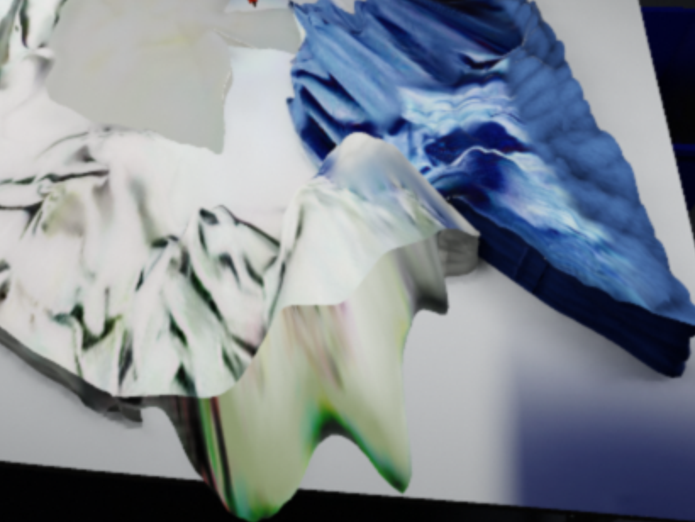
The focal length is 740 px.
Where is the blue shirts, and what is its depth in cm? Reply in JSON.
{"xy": [616, 277], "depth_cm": 137.1}
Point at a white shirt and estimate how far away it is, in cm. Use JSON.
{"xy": [178, 24], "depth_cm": 196.7}
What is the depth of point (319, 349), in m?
1.30
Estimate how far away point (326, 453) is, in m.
1.40
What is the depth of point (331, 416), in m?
1.29
